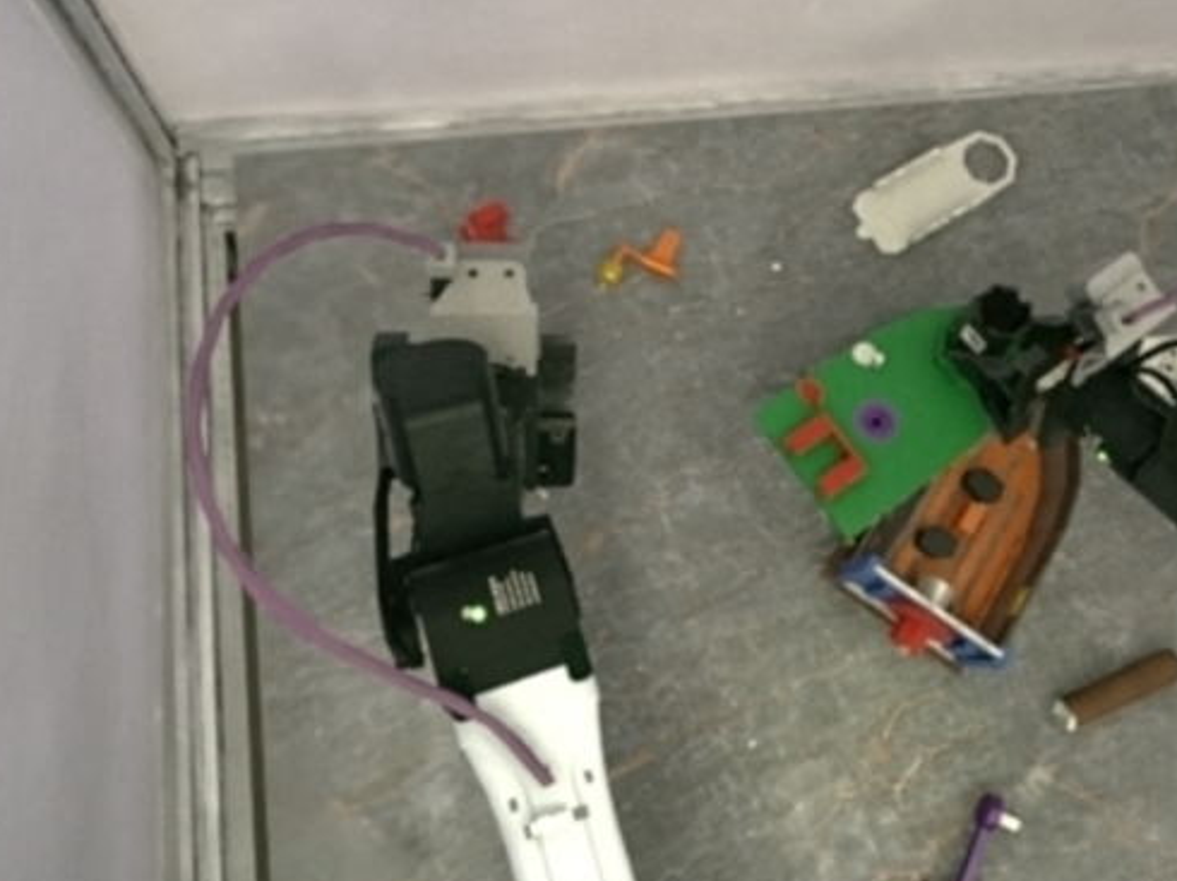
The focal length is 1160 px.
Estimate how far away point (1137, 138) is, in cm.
114.6
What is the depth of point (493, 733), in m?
0.495
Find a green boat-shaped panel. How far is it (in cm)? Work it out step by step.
Location: (892, 378)
Edges: (850, 348), (938, 474)
Size in the image = sqrt((938 - 850)**2 + (474 - 348)**2) = 154 px
True size ~ 11.2 cm
Depth = focal length * true size / size in the image = 1160 * 11.2 / 154 = 84.4 cm
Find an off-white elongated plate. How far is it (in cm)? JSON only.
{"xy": [930, 205], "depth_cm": 108.7}
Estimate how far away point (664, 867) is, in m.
0.889
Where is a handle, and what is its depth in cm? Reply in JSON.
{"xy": [1084, 699], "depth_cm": 94.9}
